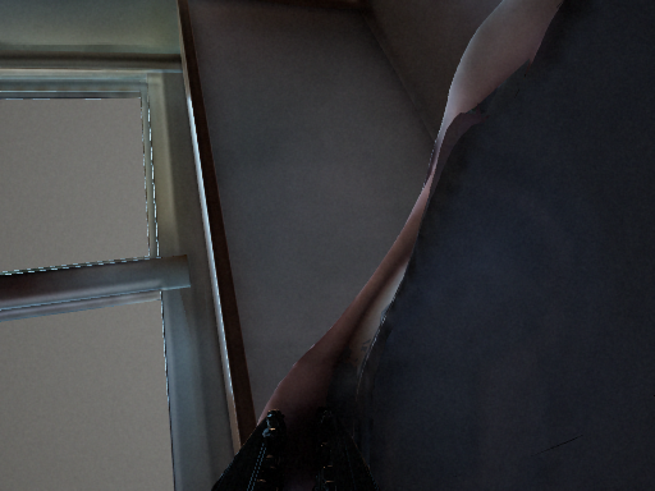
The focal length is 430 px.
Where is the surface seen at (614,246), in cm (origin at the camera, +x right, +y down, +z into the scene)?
(6.8, 0.0, 10.1)

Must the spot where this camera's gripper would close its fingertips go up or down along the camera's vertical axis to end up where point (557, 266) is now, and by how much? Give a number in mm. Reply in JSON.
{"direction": "up", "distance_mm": 37}

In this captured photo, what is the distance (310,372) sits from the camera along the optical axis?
92 millimetres

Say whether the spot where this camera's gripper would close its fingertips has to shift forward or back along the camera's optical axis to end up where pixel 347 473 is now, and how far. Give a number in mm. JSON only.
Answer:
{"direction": "back", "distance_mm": 28}

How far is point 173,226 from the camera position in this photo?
85.7 cm

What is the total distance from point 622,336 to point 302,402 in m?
0.085

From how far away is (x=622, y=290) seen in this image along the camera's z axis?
107 millimetres

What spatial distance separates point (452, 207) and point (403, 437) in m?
0.055

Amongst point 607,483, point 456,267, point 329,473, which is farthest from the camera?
point 607,483

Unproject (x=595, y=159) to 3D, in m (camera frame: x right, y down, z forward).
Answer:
(0.057, -0.018, 0.092)

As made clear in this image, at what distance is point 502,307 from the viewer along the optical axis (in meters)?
0.094

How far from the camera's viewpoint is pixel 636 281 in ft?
0.356

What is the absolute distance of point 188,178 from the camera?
0.931 m

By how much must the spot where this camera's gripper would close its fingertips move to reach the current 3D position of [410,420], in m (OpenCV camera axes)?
(0.024, -0.002, 0.003)

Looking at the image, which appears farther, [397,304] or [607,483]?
[607,483]

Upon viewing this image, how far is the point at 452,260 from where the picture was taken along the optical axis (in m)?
0.084

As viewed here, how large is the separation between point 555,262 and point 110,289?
78.9 centimetres

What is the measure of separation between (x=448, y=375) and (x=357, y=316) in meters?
0.025

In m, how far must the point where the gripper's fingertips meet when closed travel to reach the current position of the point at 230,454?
0.645

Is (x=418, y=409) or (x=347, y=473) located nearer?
(x=347, y=473)

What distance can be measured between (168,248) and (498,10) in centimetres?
81.6

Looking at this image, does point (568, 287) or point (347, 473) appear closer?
point (347, 473)

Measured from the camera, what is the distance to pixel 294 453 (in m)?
0.088

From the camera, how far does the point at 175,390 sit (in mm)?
692

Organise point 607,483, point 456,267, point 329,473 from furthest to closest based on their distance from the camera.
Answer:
point 607,483 > point 456,267 > point 329,473

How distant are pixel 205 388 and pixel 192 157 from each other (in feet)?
1.686

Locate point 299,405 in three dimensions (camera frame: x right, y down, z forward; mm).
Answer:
(-6, 33, 88)
